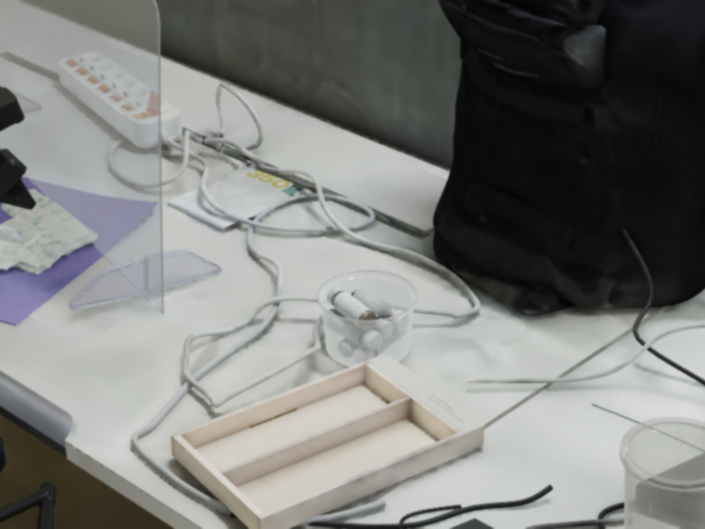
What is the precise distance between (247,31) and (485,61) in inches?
25.55

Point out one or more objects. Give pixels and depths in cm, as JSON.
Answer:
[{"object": "wooden tray", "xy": [337, 458], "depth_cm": 185.9}, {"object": "cloth", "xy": [43, 245], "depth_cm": 226.7}, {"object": "light grey cable", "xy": [290, 229], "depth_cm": 228.9}]

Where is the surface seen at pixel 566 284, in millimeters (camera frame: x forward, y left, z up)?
(2090, -255, -24)

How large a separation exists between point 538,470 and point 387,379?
0.684 feet

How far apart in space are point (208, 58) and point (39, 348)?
0.826m

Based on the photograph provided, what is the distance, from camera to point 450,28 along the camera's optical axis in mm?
2359

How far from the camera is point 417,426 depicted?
190.9cm

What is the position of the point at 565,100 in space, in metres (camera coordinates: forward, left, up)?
(2.041, -0.247, 0.191)

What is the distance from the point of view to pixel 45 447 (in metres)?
3.136

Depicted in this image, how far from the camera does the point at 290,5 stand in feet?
8.454

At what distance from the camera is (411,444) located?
187.8 cm

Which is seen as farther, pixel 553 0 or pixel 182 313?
pixel 182 313

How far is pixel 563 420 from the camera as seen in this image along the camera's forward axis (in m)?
1.918

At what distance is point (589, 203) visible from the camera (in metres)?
2.062

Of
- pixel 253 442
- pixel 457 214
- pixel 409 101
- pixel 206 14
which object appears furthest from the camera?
pixel 206 14

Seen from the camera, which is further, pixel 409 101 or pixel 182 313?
pixel 409 101

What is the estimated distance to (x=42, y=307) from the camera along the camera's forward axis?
85.00 inches

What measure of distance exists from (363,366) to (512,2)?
453mm
